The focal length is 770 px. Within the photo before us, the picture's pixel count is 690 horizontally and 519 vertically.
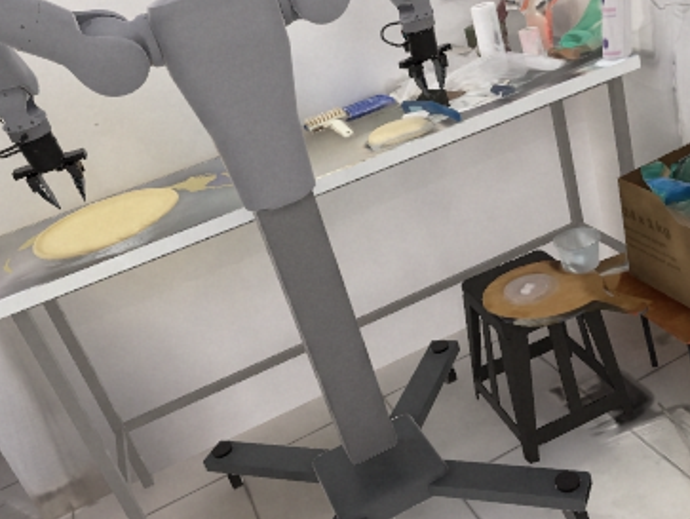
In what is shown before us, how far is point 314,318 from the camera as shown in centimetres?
165.4

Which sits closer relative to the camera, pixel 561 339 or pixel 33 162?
pixel 33 162

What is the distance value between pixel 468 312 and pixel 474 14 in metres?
0.80

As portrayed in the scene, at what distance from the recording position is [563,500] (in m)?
1.63

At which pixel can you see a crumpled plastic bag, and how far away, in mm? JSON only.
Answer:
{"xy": [498, 71], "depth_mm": 1945}

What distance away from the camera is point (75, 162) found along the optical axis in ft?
5.29

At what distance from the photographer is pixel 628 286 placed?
5.904ft

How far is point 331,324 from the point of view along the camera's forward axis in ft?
5.48

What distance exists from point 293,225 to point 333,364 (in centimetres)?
33.7

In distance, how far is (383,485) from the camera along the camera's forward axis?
1809 millimetres

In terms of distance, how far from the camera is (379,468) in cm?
186.5

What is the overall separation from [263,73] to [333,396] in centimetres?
72.3

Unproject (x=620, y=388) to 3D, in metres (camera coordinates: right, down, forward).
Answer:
(0.712, 0.336, 1.937)

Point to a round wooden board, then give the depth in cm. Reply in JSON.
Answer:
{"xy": [555, 308], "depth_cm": 178.7}

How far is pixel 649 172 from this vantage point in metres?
1.68

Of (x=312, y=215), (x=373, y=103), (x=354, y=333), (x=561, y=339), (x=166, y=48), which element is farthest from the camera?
(x=373, y=103)

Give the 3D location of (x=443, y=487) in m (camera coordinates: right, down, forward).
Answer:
(0.229, 0.528, 1.782)

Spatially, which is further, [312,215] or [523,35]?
[523,35]

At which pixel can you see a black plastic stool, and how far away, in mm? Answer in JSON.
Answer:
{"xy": [508, 335], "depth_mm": 1820}

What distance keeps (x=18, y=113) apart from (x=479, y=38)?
45.18 inches
